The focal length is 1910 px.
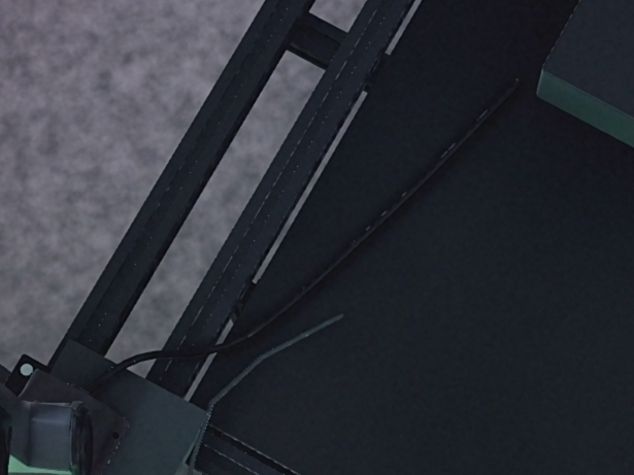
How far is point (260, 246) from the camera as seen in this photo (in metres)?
1.509

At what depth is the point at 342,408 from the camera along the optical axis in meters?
1.504

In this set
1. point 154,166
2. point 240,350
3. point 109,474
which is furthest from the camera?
point 154,166

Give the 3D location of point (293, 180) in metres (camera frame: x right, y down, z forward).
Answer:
(-0.019, -0.045, 1.519)

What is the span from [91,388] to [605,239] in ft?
1.395

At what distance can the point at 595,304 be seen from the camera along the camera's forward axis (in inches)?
59.55

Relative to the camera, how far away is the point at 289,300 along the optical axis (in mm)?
1518

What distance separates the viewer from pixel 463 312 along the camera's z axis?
4.972 feet

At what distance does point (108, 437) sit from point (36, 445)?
0.182 metres

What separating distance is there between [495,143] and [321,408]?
0.256 metres

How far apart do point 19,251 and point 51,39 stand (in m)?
0.261

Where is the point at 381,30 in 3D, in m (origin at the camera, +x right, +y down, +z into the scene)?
(0.052, -0.167, 1.542)

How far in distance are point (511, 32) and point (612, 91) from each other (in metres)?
0.123

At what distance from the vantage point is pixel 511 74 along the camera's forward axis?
5.102 ft

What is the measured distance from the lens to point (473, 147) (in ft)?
5.064

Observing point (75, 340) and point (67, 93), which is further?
point (67, 93)

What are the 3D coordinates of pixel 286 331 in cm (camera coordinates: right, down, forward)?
(-2.4, 7.4, 151.8)

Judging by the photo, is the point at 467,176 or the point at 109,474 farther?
the point at 467,176

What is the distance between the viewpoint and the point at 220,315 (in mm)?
1499

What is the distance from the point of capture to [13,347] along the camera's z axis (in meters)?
2.225

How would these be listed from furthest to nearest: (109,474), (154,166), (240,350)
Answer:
(154,166)
(240,350)
(109,474)

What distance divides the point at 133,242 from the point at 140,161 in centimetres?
76.0

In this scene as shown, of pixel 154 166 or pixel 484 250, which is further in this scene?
pixel 154 166
